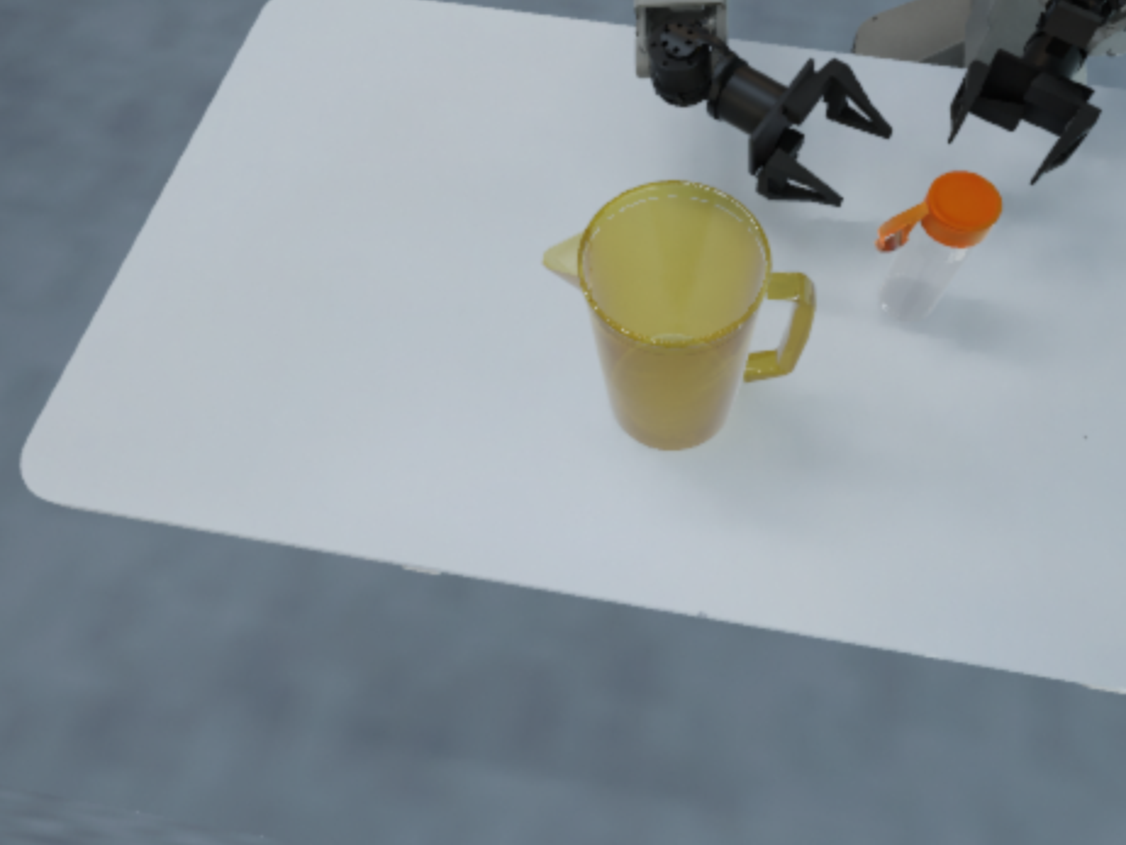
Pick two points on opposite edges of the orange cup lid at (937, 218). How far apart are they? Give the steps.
Actual size ≈ 5.8 cm
Edges: (935, 180), (939, 243)
Apparent size = √((939 − 935)² + (243 − 180)²) = 63 px
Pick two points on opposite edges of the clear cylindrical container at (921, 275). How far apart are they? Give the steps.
Actual size ≈ 6.5 cm
Edges: (894, 256), (945, 291)
Apparent size = √((945 − 894)² + (291 − 256)²) = 62 px
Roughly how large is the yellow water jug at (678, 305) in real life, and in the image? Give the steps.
Actual size ≈ 20.1 cm
Edges: (602, 207), (740, 385)
Apparent size = √((740 − 602)² + (385 − 207)²) = 225 px
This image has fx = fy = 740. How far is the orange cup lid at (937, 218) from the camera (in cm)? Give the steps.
Depth = focal length × actual size / apparent size = 740 × 5.8 / 63 = 68.1 cm
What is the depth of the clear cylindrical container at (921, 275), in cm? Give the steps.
Depth = focal length × actual size / apparent size = 740 × 6.5 / 62 = 77.6 cm
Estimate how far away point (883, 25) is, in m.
1.56
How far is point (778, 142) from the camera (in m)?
0.74
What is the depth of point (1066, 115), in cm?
74.2
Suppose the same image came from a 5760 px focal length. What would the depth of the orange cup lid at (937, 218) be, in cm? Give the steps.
Depth = focal length × actual size / apparent size = 5760 × 5.8 / 63 = 530.3 cm
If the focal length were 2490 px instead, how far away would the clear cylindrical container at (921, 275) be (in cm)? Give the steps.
Depth = focal length × actual size / apparent size = 2490 × 6.5 / 62 = 261.0 cm
